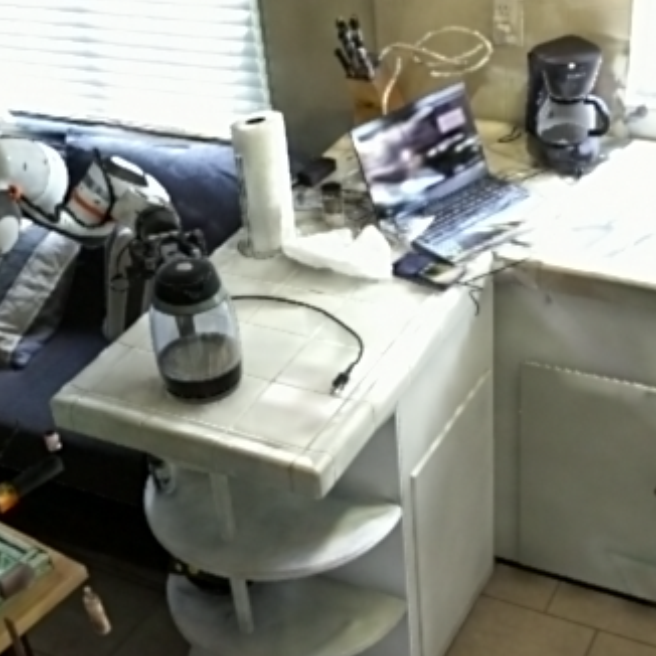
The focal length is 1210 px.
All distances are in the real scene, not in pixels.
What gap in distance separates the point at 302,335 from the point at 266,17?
1.245m

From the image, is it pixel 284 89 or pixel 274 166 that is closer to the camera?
pixel 274 166

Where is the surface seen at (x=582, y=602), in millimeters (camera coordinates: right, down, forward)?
(629, 677, 2941)

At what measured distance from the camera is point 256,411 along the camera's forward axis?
85.38 inches

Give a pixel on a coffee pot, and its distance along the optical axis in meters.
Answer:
[556, 119], 2.811 meters

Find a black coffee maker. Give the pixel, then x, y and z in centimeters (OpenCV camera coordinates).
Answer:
(558, 71), at (50.7, -55.9, 274.0)

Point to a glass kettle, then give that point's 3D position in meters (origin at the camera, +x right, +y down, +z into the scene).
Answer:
(186, 365), at (-0.249, 0.067, 2.139)

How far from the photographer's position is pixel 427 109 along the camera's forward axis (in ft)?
8.911

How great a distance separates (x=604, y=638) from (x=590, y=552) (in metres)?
0.208

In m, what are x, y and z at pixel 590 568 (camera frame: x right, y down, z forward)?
(0.639, 0.584, 2.903)

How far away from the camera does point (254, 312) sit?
8.036 feet

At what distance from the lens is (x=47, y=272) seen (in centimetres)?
332.9

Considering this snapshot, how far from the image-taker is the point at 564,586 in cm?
299.3

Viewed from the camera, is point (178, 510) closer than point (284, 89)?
Yes

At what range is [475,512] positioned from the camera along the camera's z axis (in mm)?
2791

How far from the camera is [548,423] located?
107.59 inches

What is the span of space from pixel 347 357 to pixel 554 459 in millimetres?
735

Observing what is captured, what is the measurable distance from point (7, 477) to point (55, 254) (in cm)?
62.2

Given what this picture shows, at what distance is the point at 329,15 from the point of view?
10.483ft

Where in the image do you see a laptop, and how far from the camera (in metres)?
(423, 153), 2.714 metres
